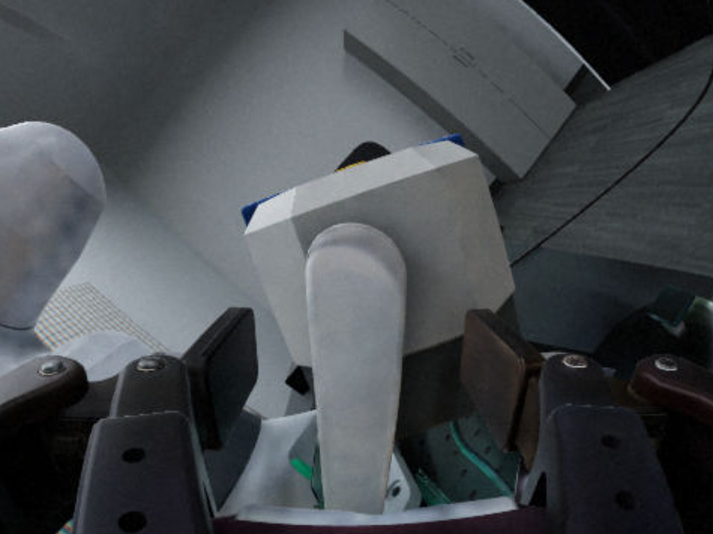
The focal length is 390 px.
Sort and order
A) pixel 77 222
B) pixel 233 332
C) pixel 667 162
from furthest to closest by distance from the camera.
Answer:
pixel 667 162, pixel 77 222, pixel 233 332

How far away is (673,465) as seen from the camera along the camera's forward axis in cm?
5.1

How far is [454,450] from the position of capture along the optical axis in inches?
11.13

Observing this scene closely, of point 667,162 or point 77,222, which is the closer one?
point 77,222

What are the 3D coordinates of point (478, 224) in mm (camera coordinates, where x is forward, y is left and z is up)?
(131, -43, 15)

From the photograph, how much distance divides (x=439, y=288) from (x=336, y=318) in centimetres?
3.4

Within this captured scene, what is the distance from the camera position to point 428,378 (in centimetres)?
13.1

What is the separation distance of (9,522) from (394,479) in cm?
24.7

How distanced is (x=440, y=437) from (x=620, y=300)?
18.8cm

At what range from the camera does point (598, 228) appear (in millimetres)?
1578

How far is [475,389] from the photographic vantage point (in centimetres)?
9.4

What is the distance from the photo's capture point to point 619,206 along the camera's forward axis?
1.52 m

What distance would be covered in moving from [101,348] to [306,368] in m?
0.13

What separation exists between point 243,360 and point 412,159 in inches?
3.11

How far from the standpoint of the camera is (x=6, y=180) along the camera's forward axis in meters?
0.16

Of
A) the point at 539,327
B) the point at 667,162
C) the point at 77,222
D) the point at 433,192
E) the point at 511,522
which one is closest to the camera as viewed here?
the point at 511,522

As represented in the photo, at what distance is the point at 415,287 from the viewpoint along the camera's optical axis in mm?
123

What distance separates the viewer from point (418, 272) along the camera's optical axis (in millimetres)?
122

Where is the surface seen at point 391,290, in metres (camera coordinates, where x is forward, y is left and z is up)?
(0.113, -0.010, -0.007)

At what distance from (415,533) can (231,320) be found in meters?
0.07

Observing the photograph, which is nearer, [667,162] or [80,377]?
[80,377]

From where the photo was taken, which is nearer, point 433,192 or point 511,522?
point 511,522

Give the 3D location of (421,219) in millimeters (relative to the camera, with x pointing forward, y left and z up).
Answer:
(119, -20, 15)
